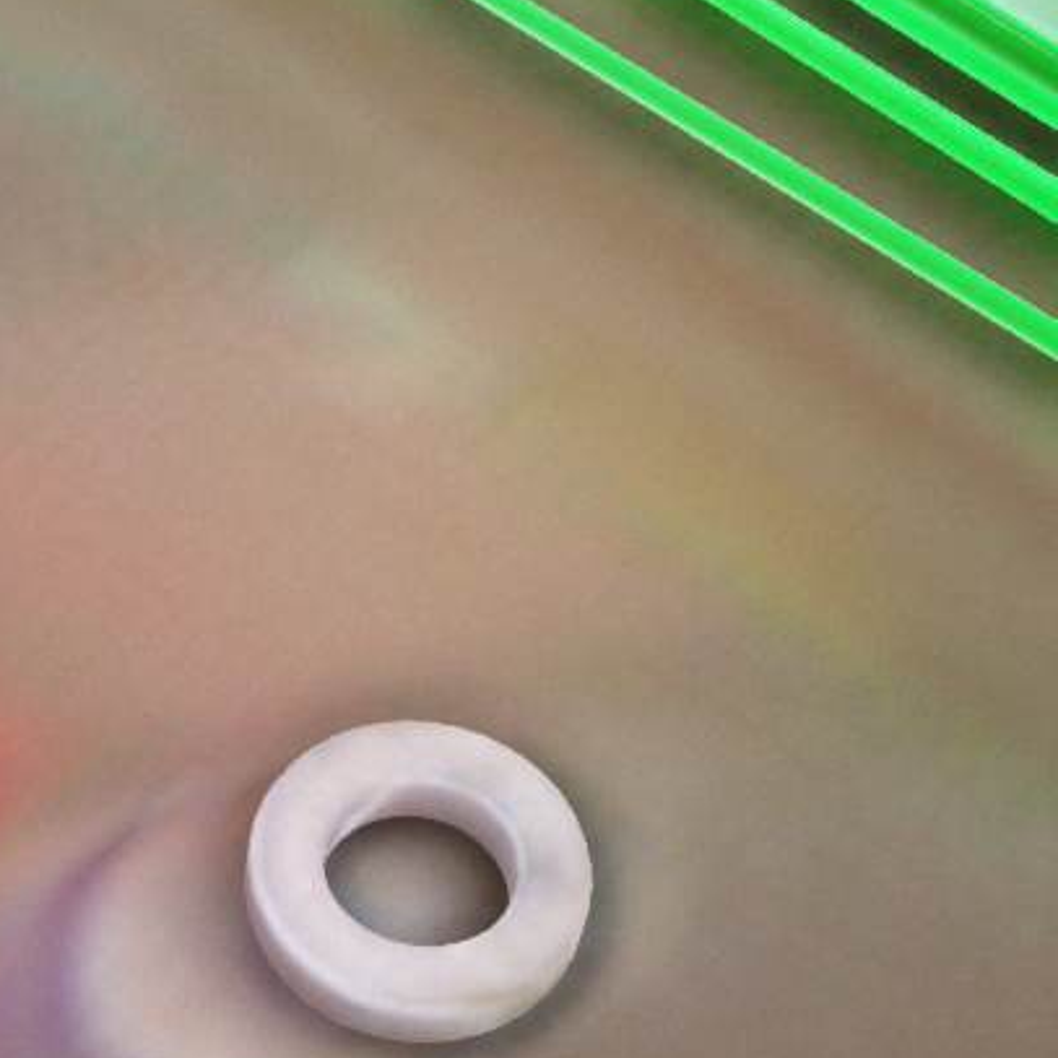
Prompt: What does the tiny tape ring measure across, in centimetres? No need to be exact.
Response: 4cm

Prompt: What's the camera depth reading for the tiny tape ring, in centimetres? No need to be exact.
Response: 35cm

